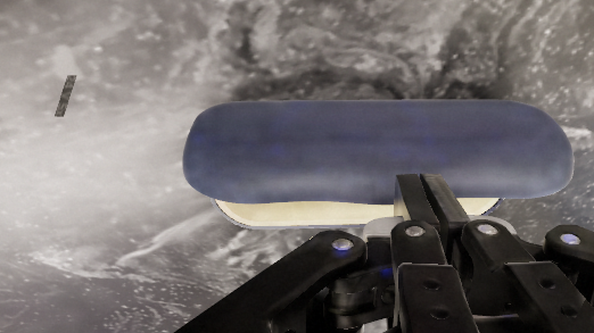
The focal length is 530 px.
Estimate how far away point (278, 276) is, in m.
0.11
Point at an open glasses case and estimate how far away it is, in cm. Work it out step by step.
Pixel: (352, 160)
Endpoints: (182, 166), (573, 159)
Apparent size = sqrt((573 - 182)**2 + (166 - 159)**2) = 391 px
Actual size ~ 14.6 cm
Depth = focal length * actual size / apparent size = 530 * 14.6 / 391 = 19.8 cm
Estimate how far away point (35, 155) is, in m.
0.27
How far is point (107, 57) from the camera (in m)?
0.23
